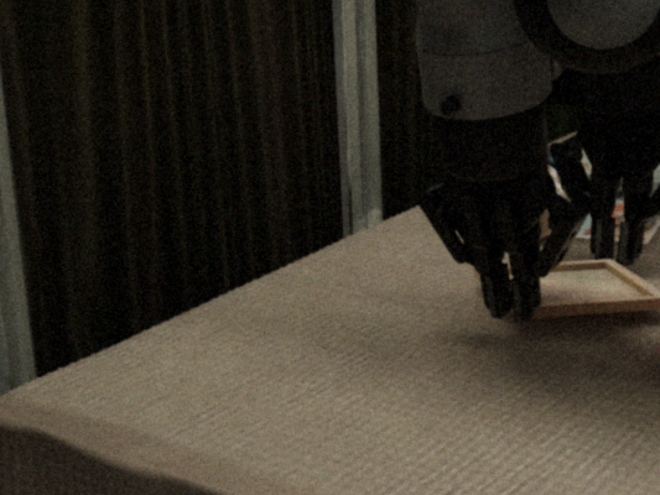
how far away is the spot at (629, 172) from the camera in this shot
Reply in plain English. The distance between the camera and the spot at (629, 172) comes out to 113.5 centimetres.
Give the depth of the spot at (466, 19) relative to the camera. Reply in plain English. The distance from the camera to the spot at (466, 19) is 88.7 centimetres.
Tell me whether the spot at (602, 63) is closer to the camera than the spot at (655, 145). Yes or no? Yes.
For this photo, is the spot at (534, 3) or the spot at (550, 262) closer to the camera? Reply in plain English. Between the spot at (534, 3) and the spot at (550, 262), the one more in the foreground is the spot at (534, 3).
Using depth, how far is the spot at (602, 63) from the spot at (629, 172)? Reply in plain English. The estimated distance from the spot at (629, 172) to the spot at (602, 63) is 34.5 centimetres.
